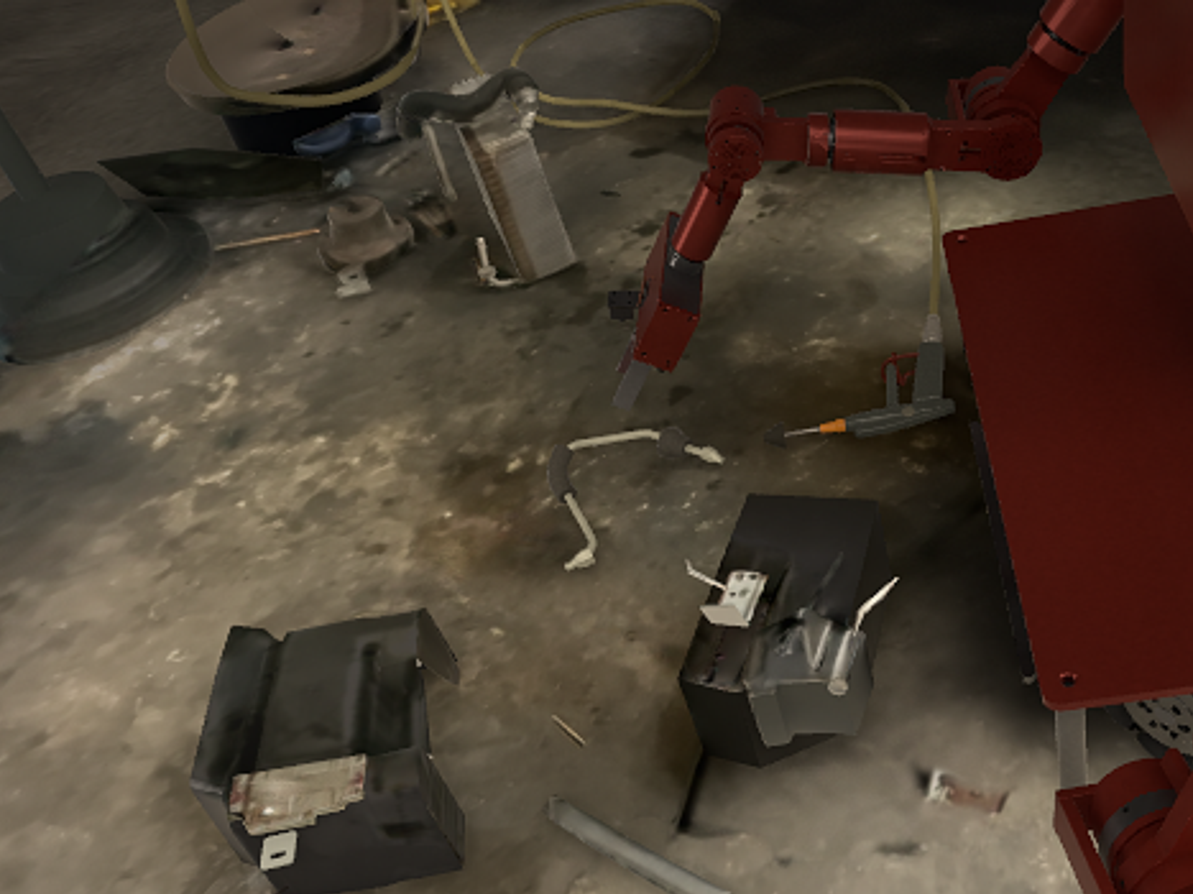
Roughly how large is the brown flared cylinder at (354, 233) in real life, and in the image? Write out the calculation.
Physical span ≈ 13.7 cm
Edge pixels: (322, 233), (413, 233)
Apparent span = 413 − 322 = 91 px
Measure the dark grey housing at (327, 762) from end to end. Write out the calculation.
Physical span ≈ 24.7 cm
Edge pixels: (314, 626), (340, 893)
Apparent span = √((340 − 314)² + (893 − 626)²) = 268 px
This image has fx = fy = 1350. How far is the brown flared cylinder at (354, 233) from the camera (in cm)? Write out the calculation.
Depth = focal length × physical span ÷ apparent span = 1350 × 13.7 ÷ 91 = 203.2 cm
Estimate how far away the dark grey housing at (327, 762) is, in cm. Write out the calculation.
Depth = focal length × physical span ÷ apparent span = 1350 × 24.7 ÷ 268 = 124.4 cm
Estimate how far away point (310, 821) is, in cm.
110.3
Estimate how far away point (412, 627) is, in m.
1.258
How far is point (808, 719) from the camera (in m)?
1.121
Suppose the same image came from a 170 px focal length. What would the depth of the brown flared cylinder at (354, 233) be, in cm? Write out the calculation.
Depth = focal length × physical span ÷ apparent span = 170 × 13.7 ÷ 91 = 25.6 cm
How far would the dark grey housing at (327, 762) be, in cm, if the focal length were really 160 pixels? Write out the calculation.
Depth = focal length × physical span ÷ apparent span = 160 × 24.7 ÷ 268 = 14.7 cm
